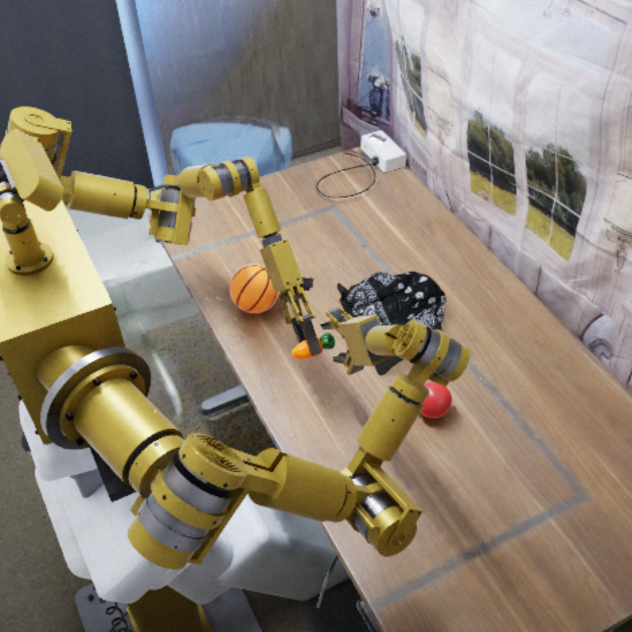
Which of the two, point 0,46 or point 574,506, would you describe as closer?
point 574,506

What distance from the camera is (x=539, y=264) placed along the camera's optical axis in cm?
187.4

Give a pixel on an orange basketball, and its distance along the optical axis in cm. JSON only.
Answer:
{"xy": [258, 297], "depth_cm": 182.8}

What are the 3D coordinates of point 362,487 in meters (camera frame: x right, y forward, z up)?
(0.073, 1.230, -0.269)

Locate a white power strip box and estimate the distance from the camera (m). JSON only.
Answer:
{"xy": [385, 144], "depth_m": 2.300}

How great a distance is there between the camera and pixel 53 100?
3.071 m

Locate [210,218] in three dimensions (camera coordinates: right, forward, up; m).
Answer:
(-0.286, 2.157, 0.264)

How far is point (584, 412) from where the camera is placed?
5.513ft

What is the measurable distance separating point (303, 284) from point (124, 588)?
0.678 meters

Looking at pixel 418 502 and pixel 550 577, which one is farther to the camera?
pixel 418 502

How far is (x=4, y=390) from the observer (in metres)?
2.871

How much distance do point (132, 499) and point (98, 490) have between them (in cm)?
8.4

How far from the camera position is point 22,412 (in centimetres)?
148.9

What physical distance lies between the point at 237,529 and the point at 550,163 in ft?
3.747

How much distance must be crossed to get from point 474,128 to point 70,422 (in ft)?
3.806

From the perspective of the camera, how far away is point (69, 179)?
1696 mm

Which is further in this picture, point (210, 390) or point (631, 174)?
point (210, 390)

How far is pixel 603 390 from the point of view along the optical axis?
172.0cm

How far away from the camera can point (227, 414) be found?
2774 millimetres
